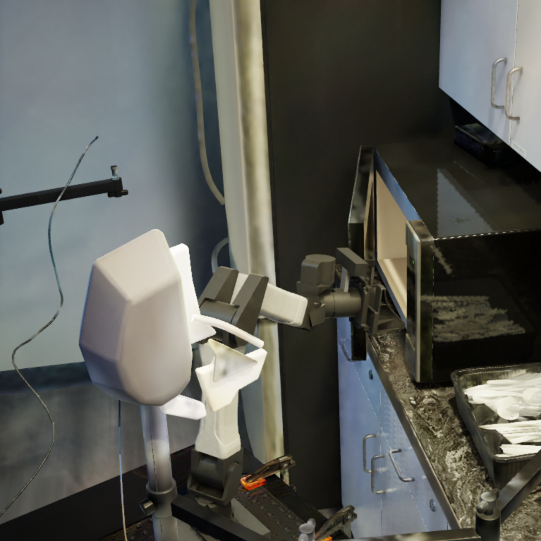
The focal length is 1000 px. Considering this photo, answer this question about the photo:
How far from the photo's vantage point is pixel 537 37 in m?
1.849

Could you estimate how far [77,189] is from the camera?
2.072 metres

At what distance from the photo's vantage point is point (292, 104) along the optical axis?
2459mm

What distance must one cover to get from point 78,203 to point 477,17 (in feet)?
5.700

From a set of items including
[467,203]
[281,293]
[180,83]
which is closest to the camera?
[281,293]

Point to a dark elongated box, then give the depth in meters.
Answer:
[474, 141], 2.315 meters

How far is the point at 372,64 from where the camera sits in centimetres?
244.7

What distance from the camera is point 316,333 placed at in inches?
107.85

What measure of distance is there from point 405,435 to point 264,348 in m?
0.748

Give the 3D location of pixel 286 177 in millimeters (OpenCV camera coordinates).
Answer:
(40, -237, 2537)

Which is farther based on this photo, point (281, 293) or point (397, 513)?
point (397, 513)

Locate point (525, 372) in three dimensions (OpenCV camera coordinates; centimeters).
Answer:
(50.8, 20.4, 198.7)

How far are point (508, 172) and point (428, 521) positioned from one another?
2.608 ft

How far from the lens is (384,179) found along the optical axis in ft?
7.711

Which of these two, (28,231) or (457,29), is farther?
(28,231)

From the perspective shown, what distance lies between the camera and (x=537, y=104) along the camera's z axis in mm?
1881

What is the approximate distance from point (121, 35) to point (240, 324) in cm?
189.5

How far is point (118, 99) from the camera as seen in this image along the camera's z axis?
332.4 cm
